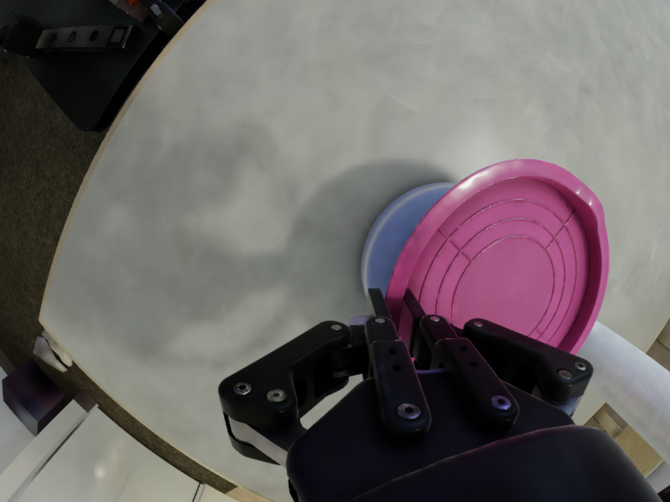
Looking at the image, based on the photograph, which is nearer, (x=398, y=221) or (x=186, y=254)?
(x=398, y=221)

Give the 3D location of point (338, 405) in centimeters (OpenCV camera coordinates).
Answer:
(0.1, 4.3, 7.8)

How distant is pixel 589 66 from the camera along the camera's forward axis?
0.214m

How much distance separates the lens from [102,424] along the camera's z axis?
119.9 centimetres

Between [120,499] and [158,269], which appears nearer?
[158,269]

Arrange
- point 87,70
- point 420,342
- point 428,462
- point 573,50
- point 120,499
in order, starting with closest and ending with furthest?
point 428,462, point 420,342, point 573,50, point 87,70, point 120,499

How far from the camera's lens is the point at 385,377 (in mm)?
79

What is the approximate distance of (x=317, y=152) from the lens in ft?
0.810

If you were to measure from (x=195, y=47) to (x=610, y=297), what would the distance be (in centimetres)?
54.0

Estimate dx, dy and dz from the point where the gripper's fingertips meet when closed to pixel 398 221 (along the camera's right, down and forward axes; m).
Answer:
(0.016, -0.051, 0.051)

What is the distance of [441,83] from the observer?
230 millimetres

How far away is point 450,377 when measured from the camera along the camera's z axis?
0.088m

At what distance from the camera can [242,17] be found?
0.216 metres

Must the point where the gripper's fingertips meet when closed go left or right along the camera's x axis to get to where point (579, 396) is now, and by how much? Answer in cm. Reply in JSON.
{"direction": "right", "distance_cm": 5.7}

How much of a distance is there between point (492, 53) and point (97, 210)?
0.427 meters

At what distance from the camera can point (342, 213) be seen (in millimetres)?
258

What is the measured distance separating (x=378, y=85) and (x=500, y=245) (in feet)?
0.536

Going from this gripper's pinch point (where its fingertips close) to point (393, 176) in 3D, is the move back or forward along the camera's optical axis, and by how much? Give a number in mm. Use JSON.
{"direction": "forward", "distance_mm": 82}

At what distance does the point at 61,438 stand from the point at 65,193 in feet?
4.112

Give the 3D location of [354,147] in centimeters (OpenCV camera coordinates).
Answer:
(1.6, -8.6, 24.5)

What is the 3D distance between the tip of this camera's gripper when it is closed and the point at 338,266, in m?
0.105

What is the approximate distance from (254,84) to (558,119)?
29.4 centimetres

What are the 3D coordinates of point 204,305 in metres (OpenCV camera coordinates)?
(-0.128, 0.053, 0.280)

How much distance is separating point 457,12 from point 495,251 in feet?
0.750

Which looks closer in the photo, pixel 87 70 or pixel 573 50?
pixel 573 50

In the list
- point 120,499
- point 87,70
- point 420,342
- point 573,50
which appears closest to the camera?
point 420,342

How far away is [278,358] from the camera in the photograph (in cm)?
9.4
